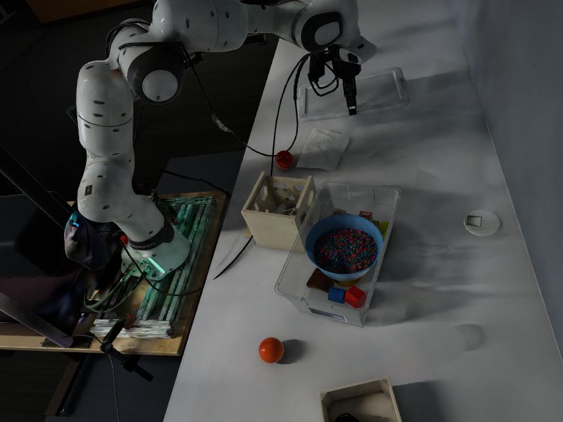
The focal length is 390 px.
- Distance of the blue container seen at (x=313, y=246) from the lens, in centimetres? Just the number.
= 91.9
- Are the camera and the white tissue sheet seen at (x=319, y=146) separated by more than 170cm? Write 1 for yes and 0 for no.
= 0
- Of the orange ball seen at (x=266, y=352) and the spot at (x=399, y=69), which sits deeper in the scene?
= spot at (x=399, y=69)
- Depth estimate for the spot at (x=330, y=128), please. In centimetres, please. Just the number.
= 130.3
- Could you estimate how far the spot at (x=366, y=1) is from the camera, in centimetres? Just the number.
= 188.2
